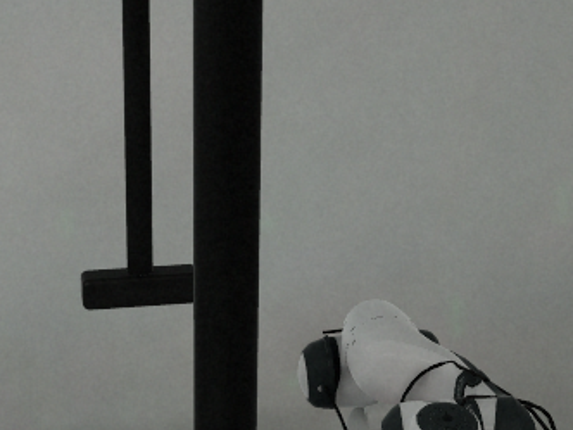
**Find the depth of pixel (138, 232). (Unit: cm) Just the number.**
107.9

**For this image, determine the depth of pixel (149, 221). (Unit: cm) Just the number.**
108.1

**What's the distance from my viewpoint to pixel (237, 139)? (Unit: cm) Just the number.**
40.9

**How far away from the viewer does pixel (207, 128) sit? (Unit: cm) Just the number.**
40.9

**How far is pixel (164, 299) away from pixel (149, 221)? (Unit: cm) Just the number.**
6.9

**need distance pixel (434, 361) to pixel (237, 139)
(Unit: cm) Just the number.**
136.3

